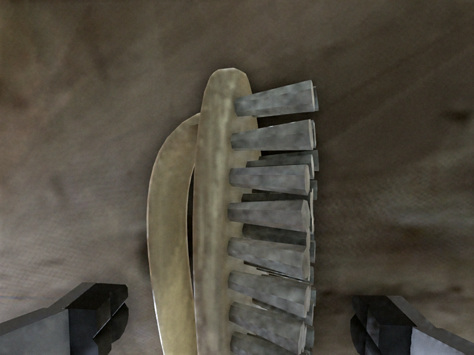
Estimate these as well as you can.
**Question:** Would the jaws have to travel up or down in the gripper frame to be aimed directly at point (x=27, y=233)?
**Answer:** up

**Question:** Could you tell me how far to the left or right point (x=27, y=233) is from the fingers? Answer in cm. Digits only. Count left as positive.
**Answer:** +8.4

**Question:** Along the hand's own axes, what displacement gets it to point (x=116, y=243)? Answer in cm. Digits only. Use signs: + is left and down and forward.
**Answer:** (+4.8, -1.9, +0.7)

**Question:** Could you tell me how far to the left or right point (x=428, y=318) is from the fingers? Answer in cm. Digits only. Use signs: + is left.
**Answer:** -7.4

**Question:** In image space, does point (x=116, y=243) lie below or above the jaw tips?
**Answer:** above

